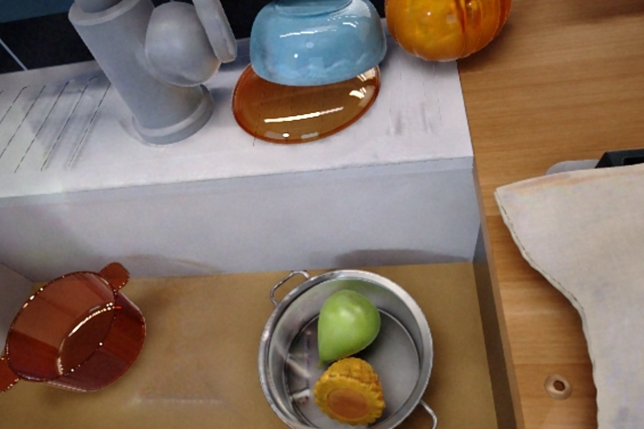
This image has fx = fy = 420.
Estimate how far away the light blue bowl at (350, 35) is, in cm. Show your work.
Physical span ≈ 7.2 cm
Edge pixels: (251, 37), (385, 37)
Span in the image = 385 − 251 = 134 px
Distance from the camera = focal length × physical span ÷ span in the image = 420 × 7.2 ÷ 134 = 22.6 cm
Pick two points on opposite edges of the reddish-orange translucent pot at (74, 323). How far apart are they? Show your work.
Physical span ≈ 7.3 cm
Edge pixels: (49, 281), (76, 391)
Span in the image = √((76 − 49)² + (391 − 281)²) = 113 px
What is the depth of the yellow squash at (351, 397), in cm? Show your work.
Physical span ≈ 3.7 cm
Edge pixels: (330, 367), (370, 423)
Span in the image = √((370 − 330)² + (423 − 367)²) = 69 px
Distance from the camera = focal length × physical span ÷ span in the image = 420 × 3.7 ÷ 69 = 22.5 cm
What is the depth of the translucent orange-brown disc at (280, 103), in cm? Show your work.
Physical span ≈ 7.8 cm
Edge pixels: (231, 103), (371, 105)
Span in the image = √((371 − 231)² + (105 − 103)²) = 140 px
Distance from the camera = focal length × physical span ÷ span in the image = 420 × 7.8 ÷ 140 = 23.4 cm
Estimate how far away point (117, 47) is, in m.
0.196
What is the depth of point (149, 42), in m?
0.199
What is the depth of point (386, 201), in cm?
22.8
